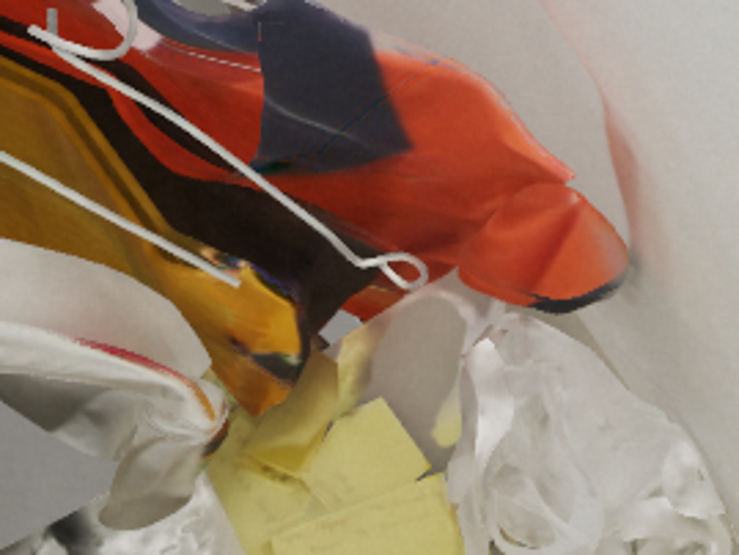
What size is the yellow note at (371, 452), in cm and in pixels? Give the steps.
True span ≈ 6.7 cm
Opposite edges: (313, 494), (403, 429)
Span in pixels = sqrt((403 - 313)^2 + (494 - 429)^2) = 111 px
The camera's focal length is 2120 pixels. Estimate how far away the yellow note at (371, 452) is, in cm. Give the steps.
Depth = focal length * true span / span in pixels = 2120 * 6.7 / 111 = 128.0 cm
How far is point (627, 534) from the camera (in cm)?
126.4
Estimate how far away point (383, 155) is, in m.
1.036
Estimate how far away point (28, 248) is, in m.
1.050
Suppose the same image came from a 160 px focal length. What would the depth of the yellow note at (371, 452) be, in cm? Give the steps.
Depth = focal length * true span / span in pixels = 160 * 6.7 / 111 = 9.7 cm
